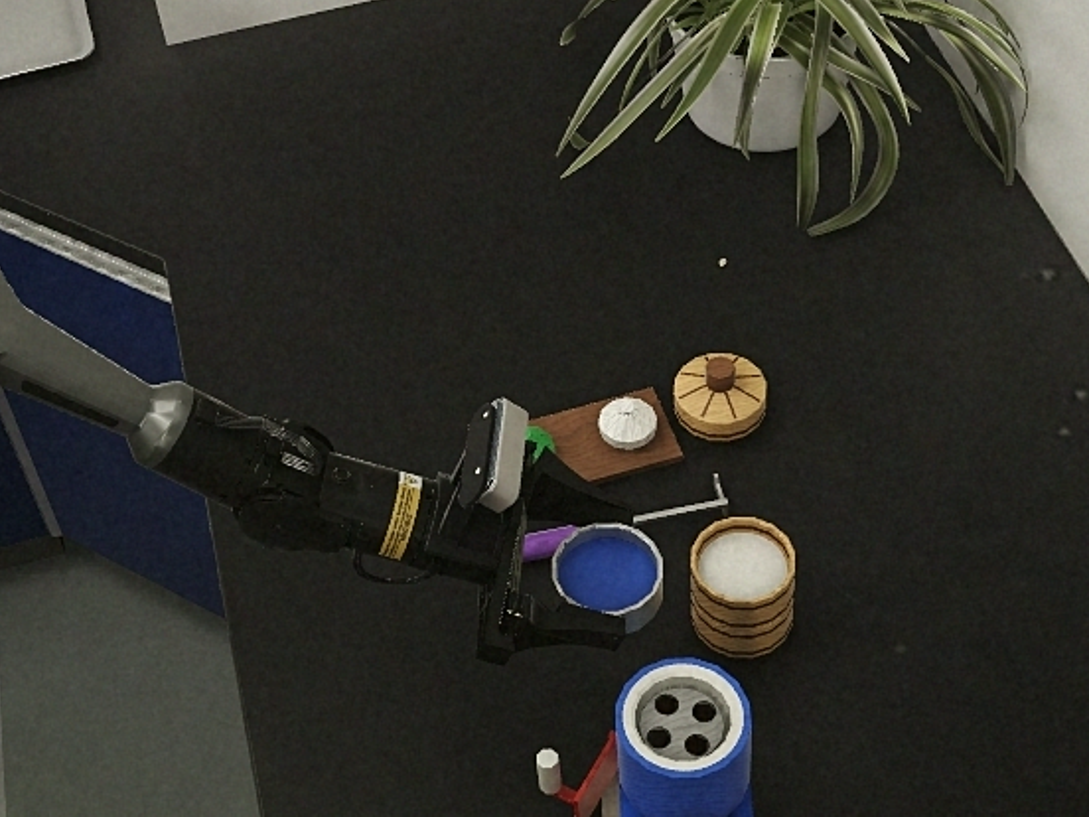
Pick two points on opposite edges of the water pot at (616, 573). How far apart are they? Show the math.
Physical size ≈ 7.5 cm
Opposite edges: (555, 552), (662, 592)
Apparent size = √((662 - 555)² + (592 - 552)²) = 114 px
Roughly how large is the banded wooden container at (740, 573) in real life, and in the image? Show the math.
Physical size ≈ 8.0 cm
Opposite edges: (742, 517), (742, 629)
Apparent size = 629 - 517 = 112 px
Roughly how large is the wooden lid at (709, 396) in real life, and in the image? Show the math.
Physical size ≈ 7.0 cm
Opposite edges: (675, 396), (765, 396)
Apparent size = 765 - 675 = 90 px
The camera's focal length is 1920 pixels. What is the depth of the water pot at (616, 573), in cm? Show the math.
Distance = focal length · physical size / apparent size = 1920 · 7.5 / 114 = 126.3 cm
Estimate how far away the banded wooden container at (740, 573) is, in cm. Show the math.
Distance = focal length · physical size / apparent size = 1920 · 8.0 / 112 = 137.1 cm
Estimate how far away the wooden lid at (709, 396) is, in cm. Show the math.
Distance = focal length · physical size / apparent size = 1920 · 7.0 / 90 = 149.3 cm
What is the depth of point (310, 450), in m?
1.175
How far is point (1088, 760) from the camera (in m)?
1.295
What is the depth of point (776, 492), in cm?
147.2
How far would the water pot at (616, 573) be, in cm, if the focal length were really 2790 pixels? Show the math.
Distance = focal length · physical size / apparent size = 2790 · 7.5 / 114 = 183.6 cm
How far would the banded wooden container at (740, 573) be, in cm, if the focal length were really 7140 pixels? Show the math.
Distance = focal length · physical size / apparent size = 7140 · 8.0 / 112 = 510.0 cm
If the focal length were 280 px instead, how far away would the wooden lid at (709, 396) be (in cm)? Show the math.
Distance = focal length · physical size / apparent size = 280 · 7.0 / 90 = 21.8 cm
